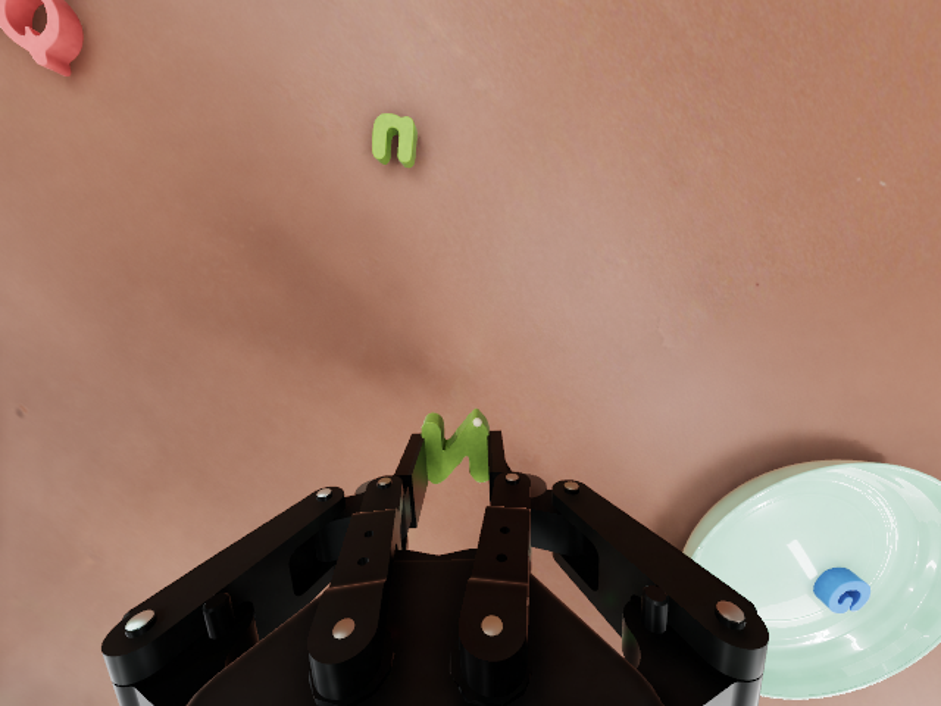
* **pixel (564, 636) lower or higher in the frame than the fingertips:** Lower.
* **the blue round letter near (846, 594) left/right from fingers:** Right 11.0 in.
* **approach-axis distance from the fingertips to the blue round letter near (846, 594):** 2.8 in.
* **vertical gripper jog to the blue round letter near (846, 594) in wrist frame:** Down 5.8 in.
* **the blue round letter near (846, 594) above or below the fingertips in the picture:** Below.
